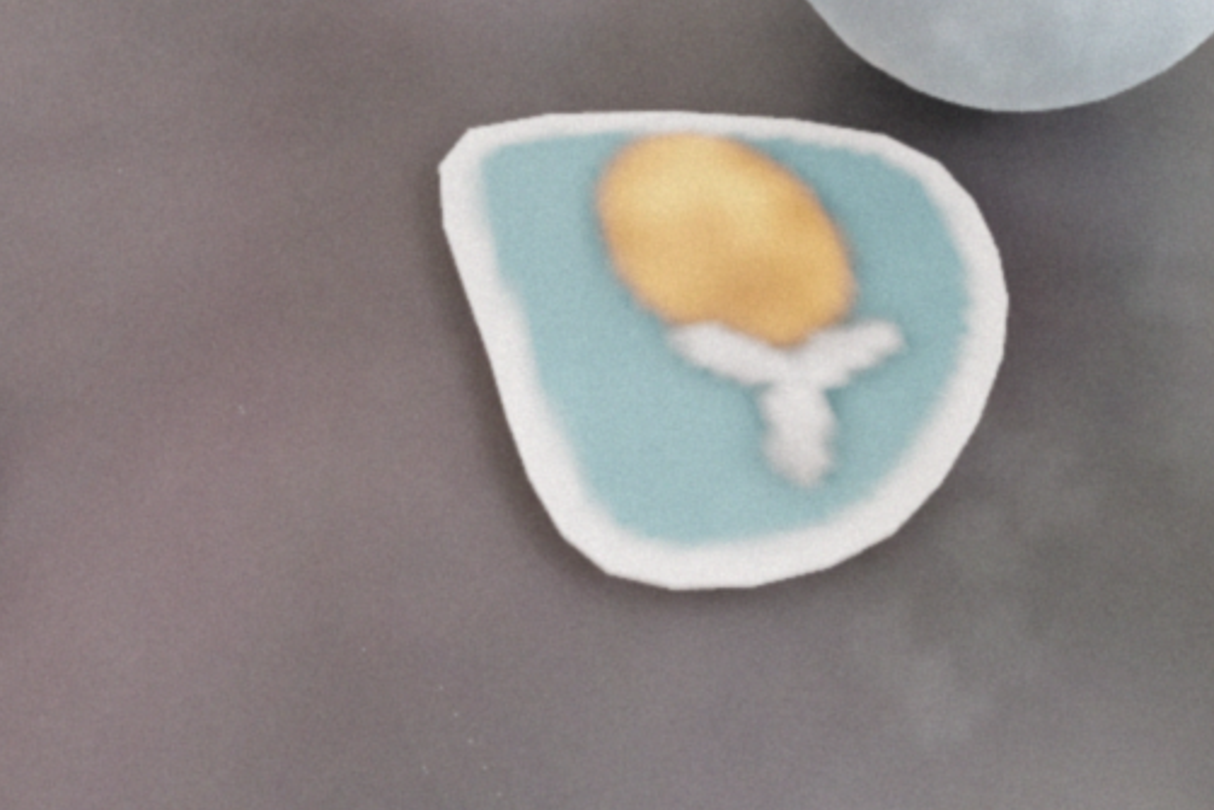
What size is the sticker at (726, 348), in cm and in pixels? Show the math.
Real size ≈ 4.7 cm
Opposite edges: (489, 355), (1003, 340)
Apparent size = sqrt((1003 - 489)^2 + (355 - 340)^2) = 514 px
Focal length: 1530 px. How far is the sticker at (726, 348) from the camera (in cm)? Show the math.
Distance from the camera = focal length * real size / apparent size = 1530 * 4.7 / 514 = 14.0 cm
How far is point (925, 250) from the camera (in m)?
0.153
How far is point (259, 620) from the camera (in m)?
0.117
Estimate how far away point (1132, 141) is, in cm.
17.2
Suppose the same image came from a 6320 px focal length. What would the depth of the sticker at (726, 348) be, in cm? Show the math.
Distance from the camera = focal length * real size / apparent size = 6320 * 4.7 / 514 = 57.8 cm
